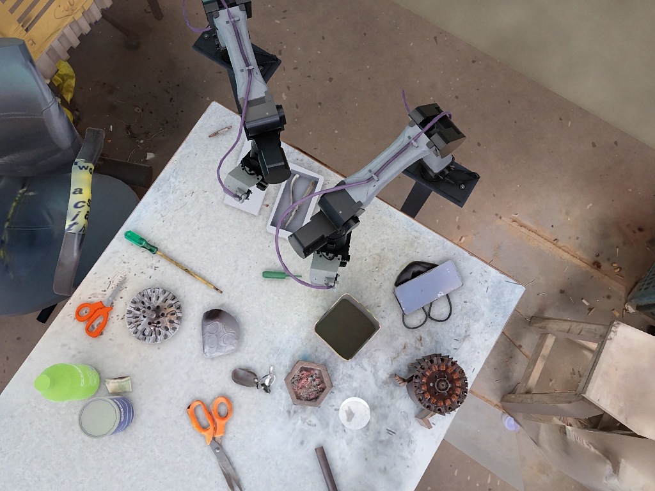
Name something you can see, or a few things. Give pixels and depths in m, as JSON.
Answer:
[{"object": "wooden stool", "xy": [627, 357], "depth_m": 1.713}, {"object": "blue-grey rectangular slab", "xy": [435, 282], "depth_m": 1.460}, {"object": "copper wound stator", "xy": [444, 385], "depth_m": 1.293}, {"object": "keys", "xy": [245, 377], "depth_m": 1.403}]

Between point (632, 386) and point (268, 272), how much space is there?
1.098 meters

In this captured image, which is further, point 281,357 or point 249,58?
point 281,357

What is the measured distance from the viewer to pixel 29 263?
68.45 inches

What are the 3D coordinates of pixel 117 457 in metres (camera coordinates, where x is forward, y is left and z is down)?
(1.367, 0.487, 0.492)

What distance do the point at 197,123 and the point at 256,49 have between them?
26.3 cm

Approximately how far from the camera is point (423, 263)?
148.3 cm

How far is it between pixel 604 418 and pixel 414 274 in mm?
1137

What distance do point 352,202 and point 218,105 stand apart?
2.077ft

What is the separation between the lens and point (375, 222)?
4.950 ft

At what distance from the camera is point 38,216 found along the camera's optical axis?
1.768 metres

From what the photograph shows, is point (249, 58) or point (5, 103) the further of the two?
point (5, 103)

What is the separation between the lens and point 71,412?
4.546 feet

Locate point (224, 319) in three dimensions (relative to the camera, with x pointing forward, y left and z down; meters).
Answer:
(1.415, 0.246, 0.177)

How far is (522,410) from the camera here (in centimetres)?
210.5

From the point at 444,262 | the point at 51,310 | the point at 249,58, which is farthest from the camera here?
the point at 51,310

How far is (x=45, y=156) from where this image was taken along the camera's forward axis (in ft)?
5.530

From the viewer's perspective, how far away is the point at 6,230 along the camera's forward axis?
1757 mm
